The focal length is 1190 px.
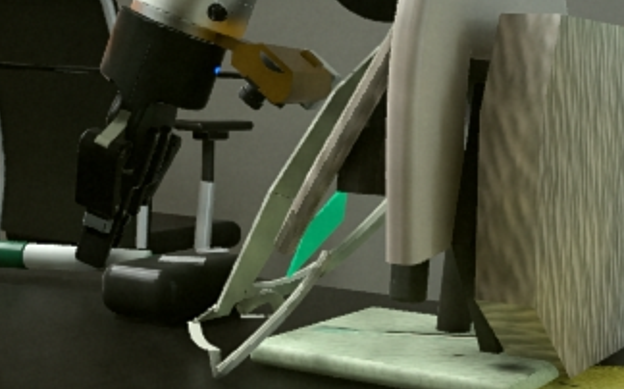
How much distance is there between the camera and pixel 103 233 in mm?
834

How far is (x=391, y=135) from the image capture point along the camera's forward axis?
53.6 centimetres

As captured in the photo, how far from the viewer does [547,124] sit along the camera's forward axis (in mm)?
543

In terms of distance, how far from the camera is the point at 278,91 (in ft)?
2.45

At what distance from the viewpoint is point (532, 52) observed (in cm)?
54.6

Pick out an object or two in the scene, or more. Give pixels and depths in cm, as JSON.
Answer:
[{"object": "marker", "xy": [56, 253], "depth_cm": 84.4}]

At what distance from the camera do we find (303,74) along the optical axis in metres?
0.78

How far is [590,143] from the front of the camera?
601mm

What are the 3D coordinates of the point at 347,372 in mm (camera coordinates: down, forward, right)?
(89, 592, 18)

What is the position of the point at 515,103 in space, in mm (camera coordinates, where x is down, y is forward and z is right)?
(-42, 543, 93)

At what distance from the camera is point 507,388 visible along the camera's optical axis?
550 mm
